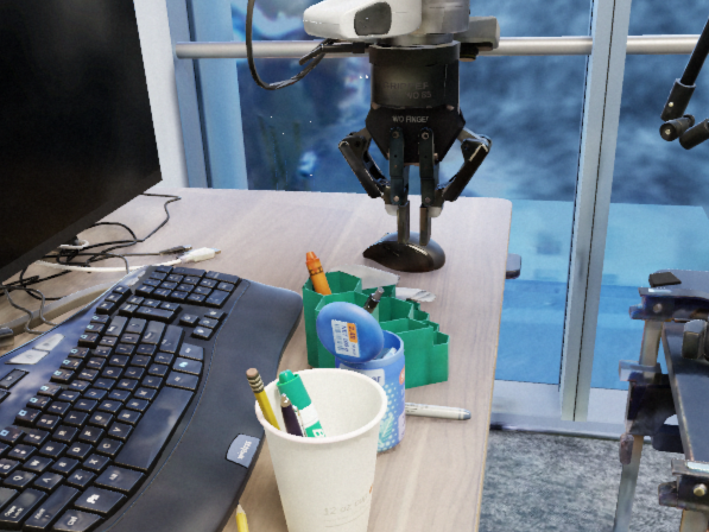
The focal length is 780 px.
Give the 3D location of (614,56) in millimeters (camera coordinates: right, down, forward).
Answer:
(507, -409, 1538)

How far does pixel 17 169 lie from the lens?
78.0 cm

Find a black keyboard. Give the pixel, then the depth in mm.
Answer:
(131, 413), 631 mm

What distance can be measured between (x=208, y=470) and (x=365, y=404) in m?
0.140

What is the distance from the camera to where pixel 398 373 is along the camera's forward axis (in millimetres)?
619

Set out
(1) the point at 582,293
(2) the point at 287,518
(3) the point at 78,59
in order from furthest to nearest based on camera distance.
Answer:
(1) the point at 582,293
(3) the point at 78,59
(2) the point at 287,518

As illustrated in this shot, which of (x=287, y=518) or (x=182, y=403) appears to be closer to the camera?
(x=287, y=518)

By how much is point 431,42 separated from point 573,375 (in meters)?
1.363

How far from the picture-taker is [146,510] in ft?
1.793

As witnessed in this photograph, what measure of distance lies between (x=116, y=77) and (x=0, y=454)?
0.529 meters

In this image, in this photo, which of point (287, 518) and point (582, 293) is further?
point (582, 293)

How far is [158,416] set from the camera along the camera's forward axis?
634 mm

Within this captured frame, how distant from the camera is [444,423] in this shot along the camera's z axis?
0.679 metres

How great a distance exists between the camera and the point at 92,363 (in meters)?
0.697

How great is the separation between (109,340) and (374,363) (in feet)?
0.920

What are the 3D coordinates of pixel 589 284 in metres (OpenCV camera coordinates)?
(0.520, 0.041, 1.730)

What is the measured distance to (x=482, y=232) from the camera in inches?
43.45

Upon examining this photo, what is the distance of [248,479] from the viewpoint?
611 millimetres
